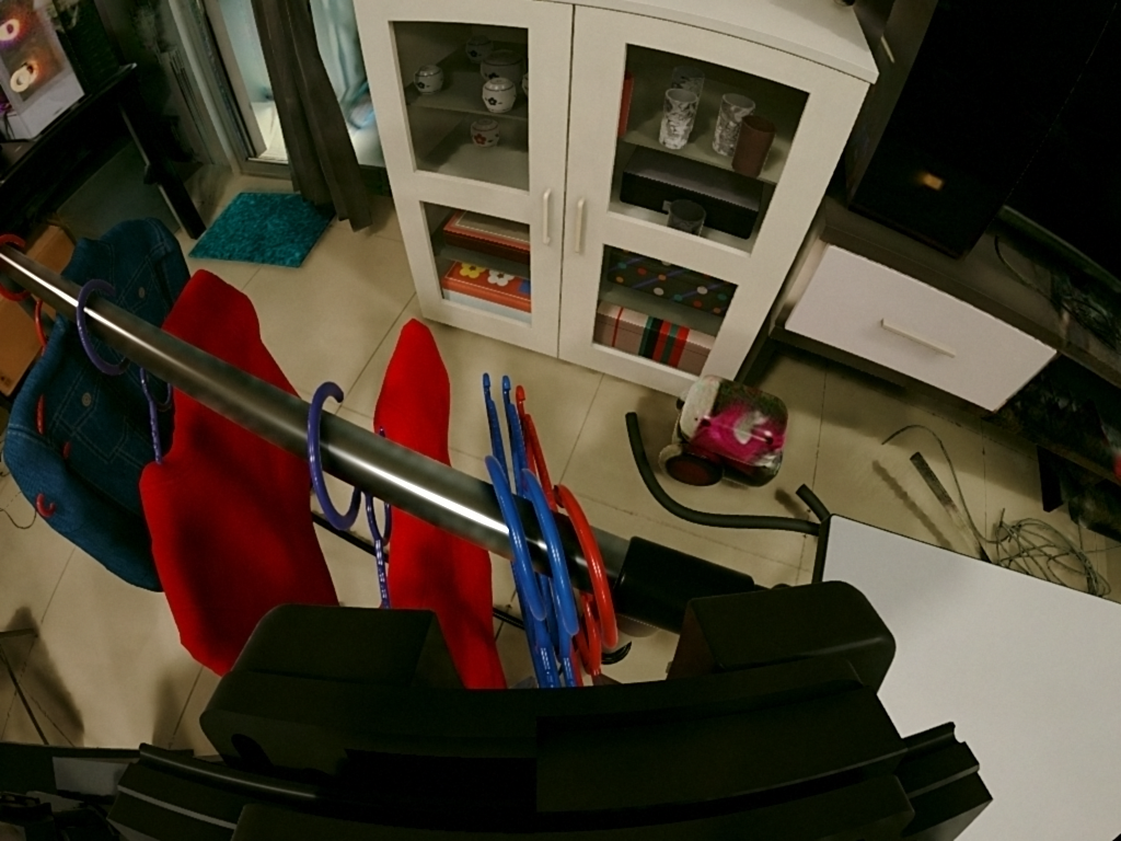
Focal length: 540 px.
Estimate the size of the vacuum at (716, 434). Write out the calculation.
Real size: about 25.0 cm
Edge pixels: (676, 422), (782, 454)
Size in the image = sqrt((782 - 676)^2 + (454 - 422)^2) = 111 px
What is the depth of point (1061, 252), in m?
0.70
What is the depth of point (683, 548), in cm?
115.2
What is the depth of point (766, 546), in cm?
115.4
